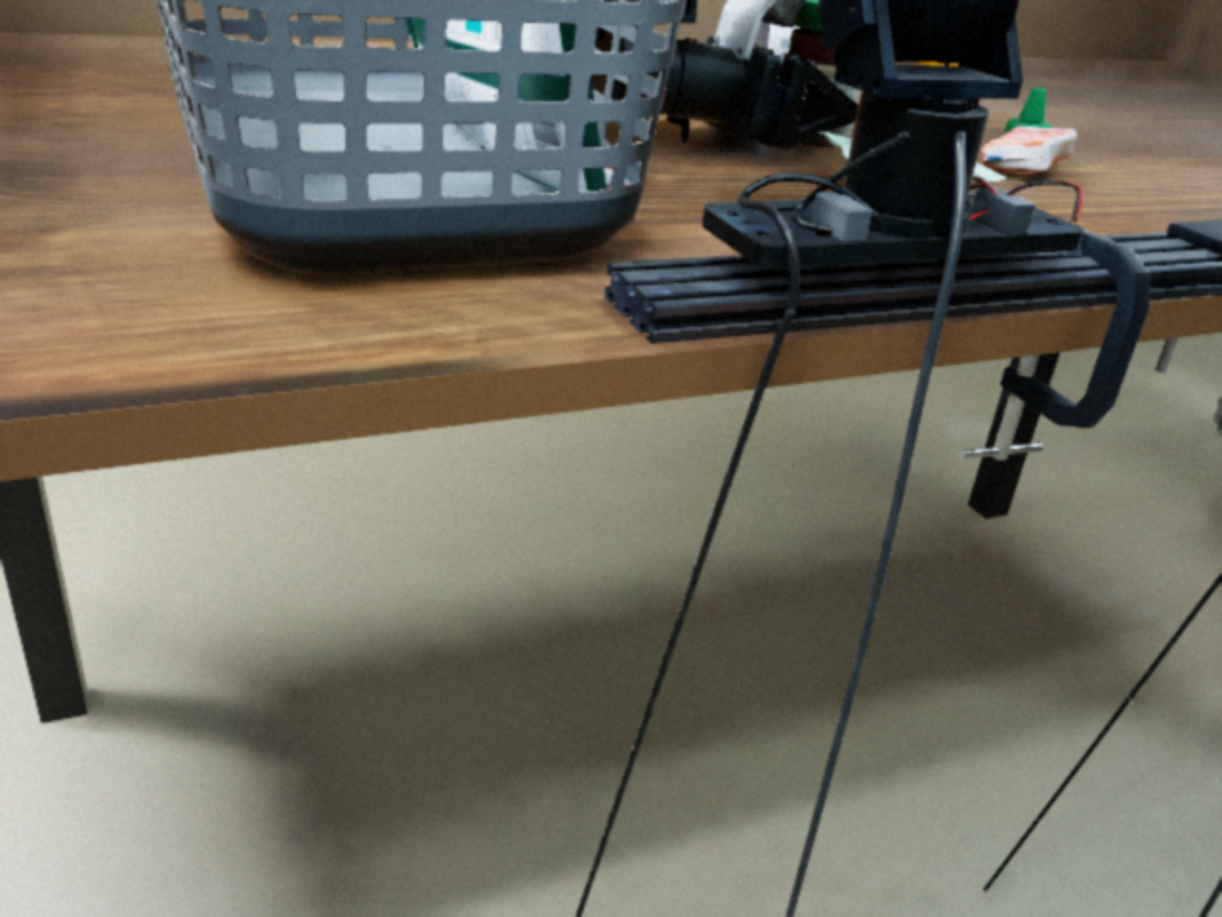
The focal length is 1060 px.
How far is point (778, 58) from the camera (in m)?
0.80
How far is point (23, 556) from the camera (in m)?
1.12
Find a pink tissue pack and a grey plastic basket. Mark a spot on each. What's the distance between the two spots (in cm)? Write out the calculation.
Pink tissue pack: at (1005, 155), depth ≈ 83.9 cm
Grey plastic basket: at (419, 180), depth ≈ 60.7 cm
Difference in the image plane ≈ 43.1 cm
Depth difference = 83.9 − 60.7 = 23.2 cm
Total distance = √(difference in the image plane² + depth difference²) = √(43.1² + 23.2²) = 48.9 cm
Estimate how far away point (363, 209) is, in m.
0.50
